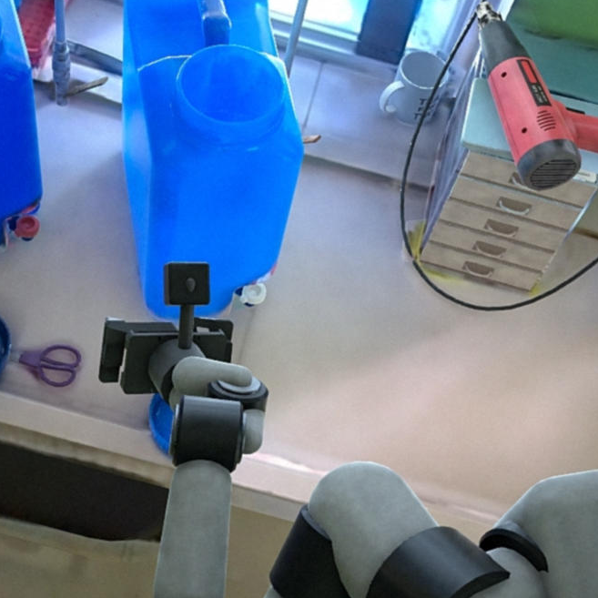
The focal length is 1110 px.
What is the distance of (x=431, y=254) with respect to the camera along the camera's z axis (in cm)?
154.8

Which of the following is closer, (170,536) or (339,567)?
(339,567)

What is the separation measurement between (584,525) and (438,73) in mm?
1063

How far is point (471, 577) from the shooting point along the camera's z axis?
2.343 feet

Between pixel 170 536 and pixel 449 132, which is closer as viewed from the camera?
pixel 170 536

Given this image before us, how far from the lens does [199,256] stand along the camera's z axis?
132.5 centimetres

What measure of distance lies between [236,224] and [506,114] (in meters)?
0.342

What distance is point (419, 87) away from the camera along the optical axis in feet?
5.325

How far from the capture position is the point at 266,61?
117.4cm

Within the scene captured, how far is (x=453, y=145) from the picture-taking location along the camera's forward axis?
1.532m

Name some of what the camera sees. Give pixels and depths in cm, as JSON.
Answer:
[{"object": "black heat gun cord", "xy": [435, 288], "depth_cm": 155.4}, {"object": "dark rectangular slab", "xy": [385, 9], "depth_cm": 165.8}, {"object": "red heat gun", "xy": [541, 129], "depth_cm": 126.6}, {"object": "purple scissors", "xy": [30, 359], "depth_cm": 140.9}]

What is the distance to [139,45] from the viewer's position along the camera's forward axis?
1.277 m

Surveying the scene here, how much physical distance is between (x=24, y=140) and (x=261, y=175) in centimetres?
29.6

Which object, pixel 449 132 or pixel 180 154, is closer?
pixel 180 154

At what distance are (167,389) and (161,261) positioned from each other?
29.2 cm

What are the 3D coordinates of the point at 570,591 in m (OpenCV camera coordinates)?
(0.174, 0.188, 0.717)

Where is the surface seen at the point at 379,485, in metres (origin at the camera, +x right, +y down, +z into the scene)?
(0.057, 0.134, 0.800)

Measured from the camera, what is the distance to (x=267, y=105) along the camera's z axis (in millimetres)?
1222
